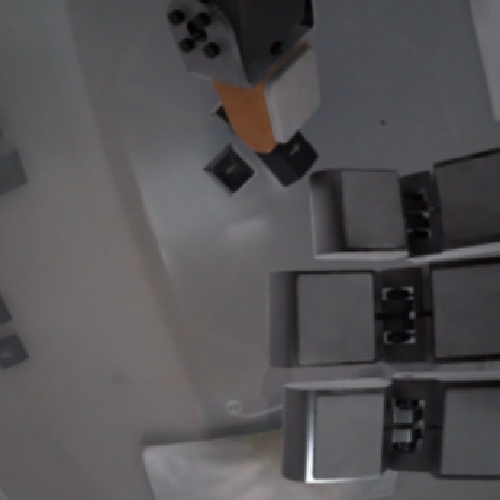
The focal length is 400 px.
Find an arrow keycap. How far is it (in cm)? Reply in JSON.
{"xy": [222, 167], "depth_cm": 16.0}
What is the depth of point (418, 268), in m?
0.120
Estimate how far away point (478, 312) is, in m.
0.101
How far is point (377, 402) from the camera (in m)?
0.103
